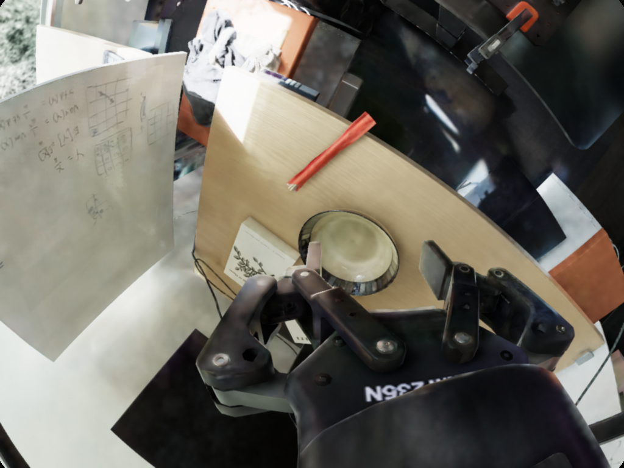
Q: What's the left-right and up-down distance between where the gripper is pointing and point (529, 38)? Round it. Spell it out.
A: twenty-two centimetres to the right and twenty-three centimetres up
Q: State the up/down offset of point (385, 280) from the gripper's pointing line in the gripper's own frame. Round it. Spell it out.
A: twenty centimetres down
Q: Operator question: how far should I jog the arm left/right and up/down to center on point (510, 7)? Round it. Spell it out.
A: nineteen centimetres to the right and twenty-six centimetres up
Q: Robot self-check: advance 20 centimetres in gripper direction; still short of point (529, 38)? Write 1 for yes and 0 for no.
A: 0
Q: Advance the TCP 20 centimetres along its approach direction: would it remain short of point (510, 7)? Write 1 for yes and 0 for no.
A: 0
